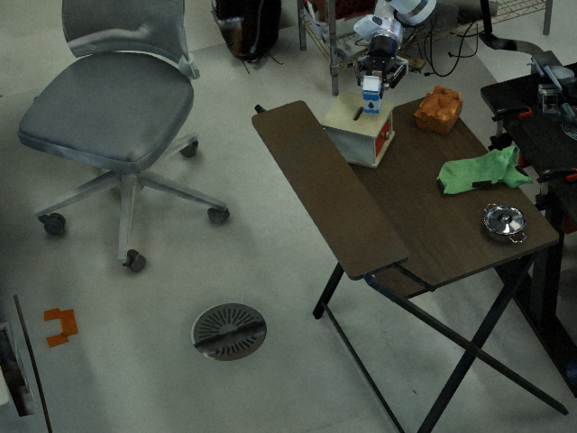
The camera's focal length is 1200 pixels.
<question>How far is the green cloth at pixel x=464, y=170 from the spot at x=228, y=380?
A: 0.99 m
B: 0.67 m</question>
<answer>A</answer>
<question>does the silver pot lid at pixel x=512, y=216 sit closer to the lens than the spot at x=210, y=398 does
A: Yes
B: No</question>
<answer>A</answer>
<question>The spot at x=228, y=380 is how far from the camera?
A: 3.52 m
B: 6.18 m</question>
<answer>A</answer>
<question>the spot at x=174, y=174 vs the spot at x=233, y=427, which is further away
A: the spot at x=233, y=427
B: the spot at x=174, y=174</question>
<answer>B</answer>
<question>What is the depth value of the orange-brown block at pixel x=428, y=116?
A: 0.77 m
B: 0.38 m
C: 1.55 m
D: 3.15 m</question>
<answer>D</answer>
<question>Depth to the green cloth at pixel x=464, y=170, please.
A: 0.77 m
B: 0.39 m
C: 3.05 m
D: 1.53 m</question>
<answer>C</answer>
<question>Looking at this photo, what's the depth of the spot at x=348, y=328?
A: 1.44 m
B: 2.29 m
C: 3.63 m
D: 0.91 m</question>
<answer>C</answer>
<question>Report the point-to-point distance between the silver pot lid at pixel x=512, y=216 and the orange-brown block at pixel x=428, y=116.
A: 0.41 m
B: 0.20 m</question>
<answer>A</answer>
